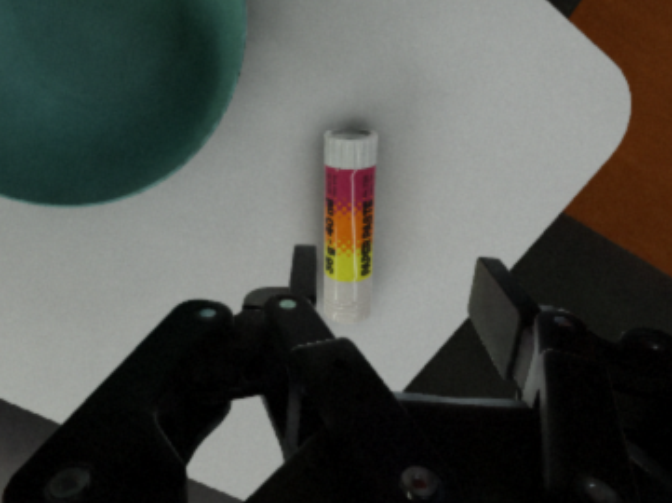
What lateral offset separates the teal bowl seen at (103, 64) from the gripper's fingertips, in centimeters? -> 14.1 centimeters to the left.
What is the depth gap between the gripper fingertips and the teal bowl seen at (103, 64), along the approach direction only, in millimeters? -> 130 millimeters.
